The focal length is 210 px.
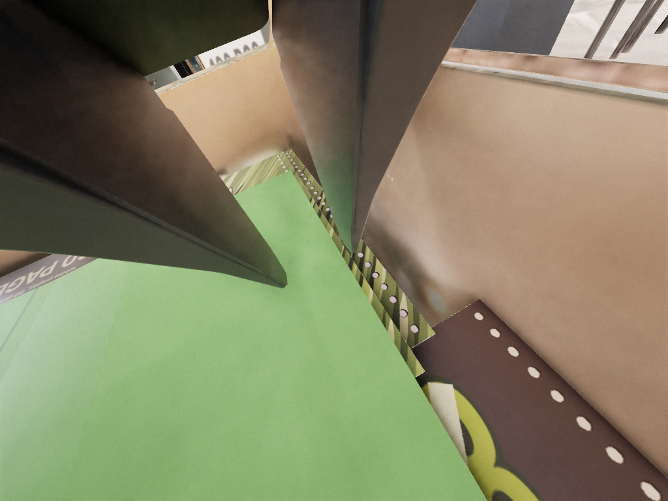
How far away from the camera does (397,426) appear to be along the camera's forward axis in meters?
0.066

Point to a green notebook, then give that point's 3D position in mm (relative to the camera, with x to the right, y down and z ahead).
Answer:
(245, 178), at (-77, -63, 179)

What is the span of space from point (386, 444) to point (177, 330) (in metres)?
0.104

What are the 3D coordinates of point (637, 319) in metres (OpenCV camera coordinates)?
(0.067, 0.015, 0.045)

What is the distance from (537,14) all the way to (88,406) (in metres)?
0.602

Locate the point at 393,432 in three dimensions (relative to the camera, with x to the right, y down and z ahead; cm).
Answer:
(1.9, 5.8, 6.5)

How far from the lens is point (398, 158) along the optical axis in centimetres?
9.8

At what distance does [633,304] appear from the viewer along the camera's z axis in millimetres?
45

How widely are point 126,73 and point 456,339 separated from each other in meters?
0.132

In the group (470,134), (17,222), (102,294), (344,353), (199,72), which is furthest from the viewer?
(199,72)

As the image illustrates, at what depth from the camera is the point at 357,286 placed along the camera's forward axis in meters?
0.096

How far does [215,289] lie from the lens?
11.3 cm

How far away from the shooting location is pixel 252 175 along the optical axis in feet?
0.589

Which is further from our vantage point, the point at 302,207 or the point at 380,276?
the point at 302,207

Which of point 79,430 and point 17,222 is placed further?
point 79,430

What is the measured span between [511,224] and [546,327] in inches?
1.46

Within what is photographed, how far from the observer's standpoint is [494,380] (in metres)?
0.073

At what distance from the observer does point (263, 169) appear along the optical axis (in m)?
0.181

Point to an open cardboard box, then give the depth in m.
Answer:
[552, 67], 0.042 m
